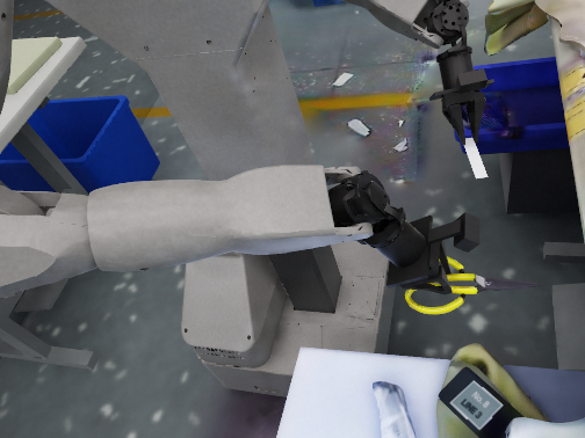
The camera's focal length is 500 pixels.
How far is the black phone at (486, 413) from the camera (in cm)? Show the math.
Physical size ≈ 7.6 cm
Endpoints: (471, 429), (502, 398)
Size in pixels = sqrt((502 - 471)^2 + (429 - 398)^2) = 44 px
Distance from the camera = focal length * physical size / size in pixels = 500 * 7.6 / 44 = 86.4 cm
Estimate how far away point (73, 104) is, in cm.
218.3
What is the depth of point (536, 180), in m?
1.57
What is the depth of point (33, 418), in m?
1.65
